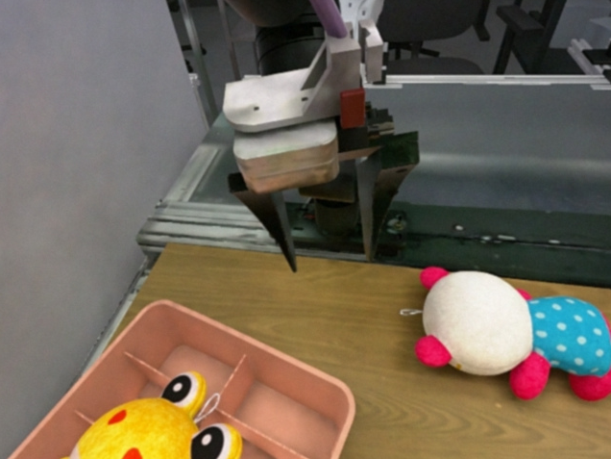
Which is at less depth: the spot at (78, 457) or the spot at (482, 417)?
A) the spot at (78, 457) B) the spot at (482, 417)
A)
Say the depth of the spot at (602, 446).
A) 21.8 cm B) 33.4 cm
B)
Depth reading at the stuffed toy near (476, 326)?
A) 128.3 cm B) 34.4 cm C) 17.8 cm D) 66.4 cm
B)
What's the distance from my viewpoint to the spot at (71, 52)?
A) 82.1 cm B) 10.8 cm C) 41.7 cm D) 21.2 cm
C)
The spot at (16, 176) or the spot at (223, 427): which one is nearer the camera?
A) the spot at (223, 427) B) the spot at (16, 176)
A)
